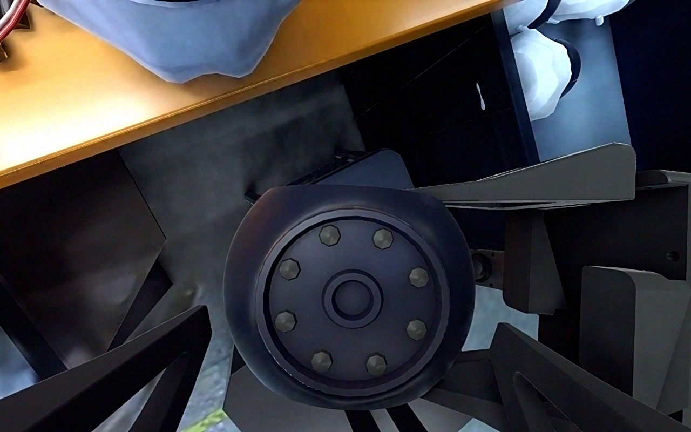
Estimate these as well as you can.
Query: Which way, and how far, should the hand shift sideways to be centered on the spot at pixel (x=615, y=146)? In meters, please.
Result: Right 0.089 meters
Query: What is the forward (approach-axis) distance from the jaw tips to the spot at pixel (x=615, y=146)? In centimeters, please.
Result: Roughly 2.7 centimeters
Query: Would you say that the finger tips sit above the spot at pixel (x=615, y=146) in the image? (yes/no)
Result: No
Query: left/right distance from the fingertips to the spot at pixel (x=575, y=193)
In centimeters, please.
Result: Right 7.7 centimeters
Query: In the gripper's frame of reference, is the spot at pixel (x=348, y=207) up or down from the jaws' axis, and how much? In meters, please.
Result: Up 0.043 meters
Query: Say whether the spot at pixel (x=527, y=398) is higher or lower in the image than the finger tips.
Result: Lower
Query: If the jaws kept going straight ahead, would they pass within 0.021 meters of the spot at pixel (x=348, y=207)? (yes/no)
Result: No
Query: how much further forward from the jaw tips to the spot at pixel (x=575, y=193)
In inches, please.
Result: Roughly 0.9 inches
